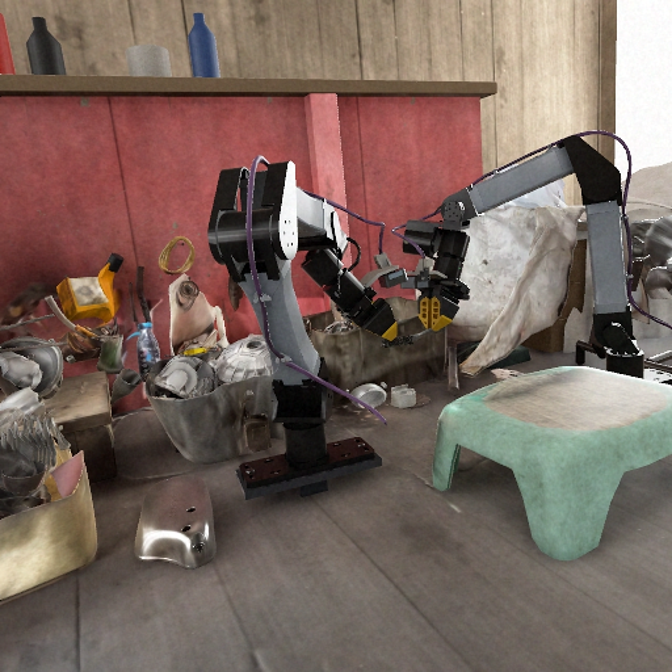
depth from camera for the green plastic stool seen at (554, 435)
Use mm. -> 643 mm
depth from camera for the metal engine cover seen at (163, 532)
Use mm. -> 696 mm
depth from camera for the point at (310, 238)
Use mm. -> 865 mm
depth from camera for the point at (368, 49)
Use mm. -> 2438 mm
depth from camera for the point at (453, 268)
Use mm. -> 1065 mm
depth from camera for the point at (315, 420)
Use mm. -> 790 mm
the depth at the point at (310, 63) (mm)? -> 2333 mm
